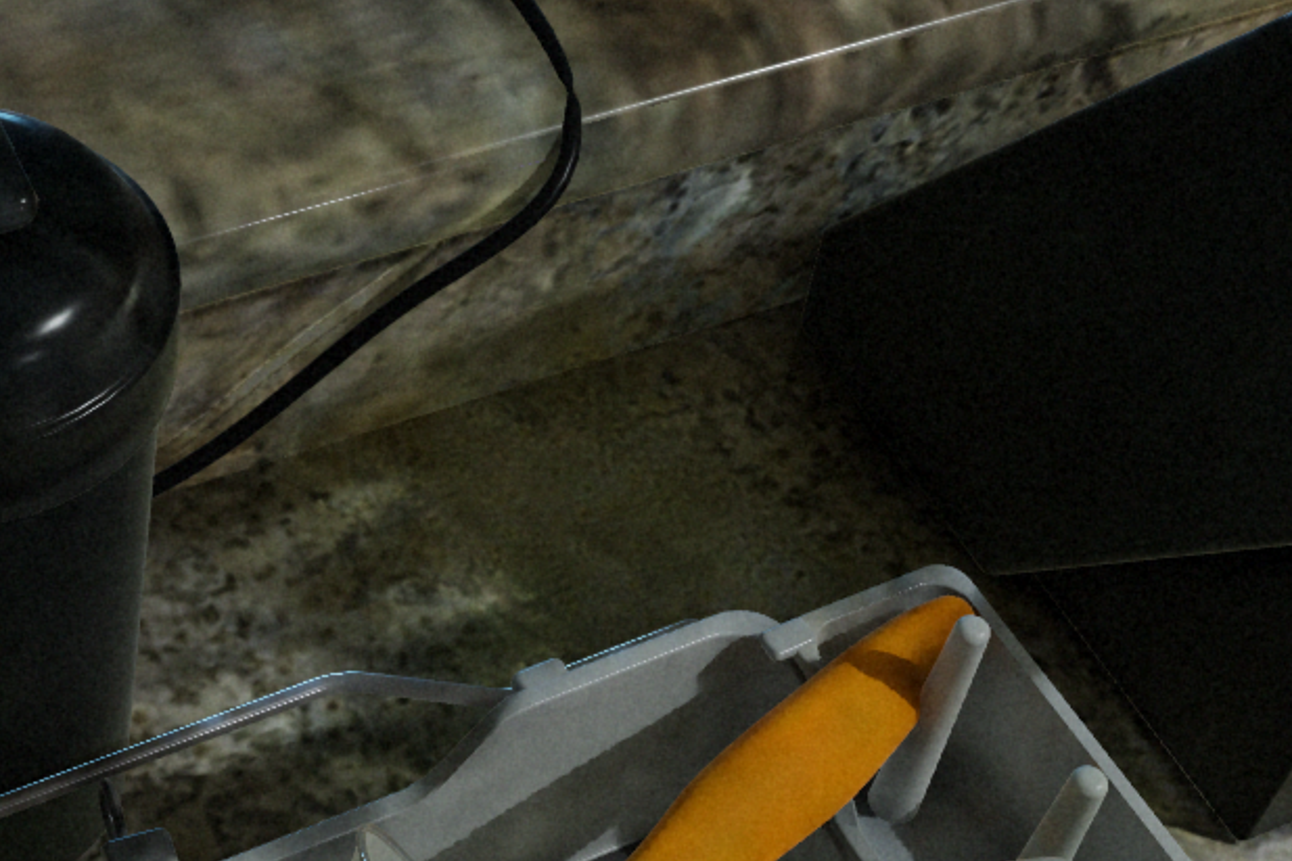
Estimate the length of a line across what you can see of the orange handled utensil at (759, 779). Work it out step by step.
Real span ≈ 2.5 cm
Edge pixels: (729, 743), (806, 836)
Apparent span = √((806 - 729)² + (836 - 743)²) = 121 px
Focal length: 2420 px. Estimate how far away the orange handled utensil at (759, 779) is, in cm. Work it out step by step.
Depth = focal length × real span / apparent span = 2420 × 2.5 / 121 = 50.0 cm
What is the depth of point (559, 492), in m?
0.69
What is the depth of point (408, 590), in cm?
66.1
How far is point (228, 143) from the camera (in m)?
0.61
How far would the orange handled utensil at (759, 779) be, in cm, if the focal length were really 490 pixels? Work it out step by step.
Depth = focal length × real span / apparent span = 490 × 2.5 / 121 = 10.1 cm
